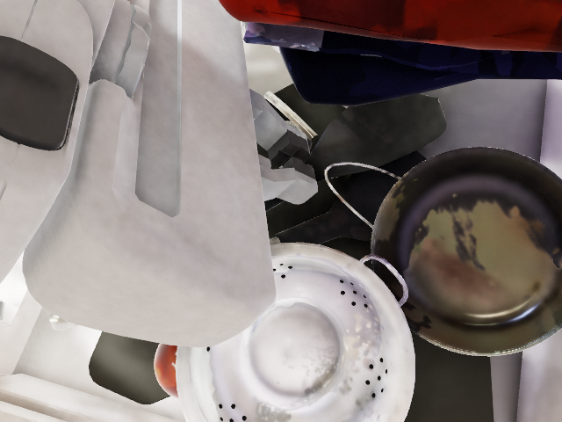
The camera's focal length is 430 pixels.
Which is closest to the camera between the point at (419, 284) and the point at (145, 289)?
the point at (145, 289)
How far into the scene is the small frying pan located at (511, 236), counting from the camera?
~7.7 in
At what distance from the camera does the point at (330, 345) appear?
~9.1 in
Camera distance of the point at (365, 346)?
~8.4 in
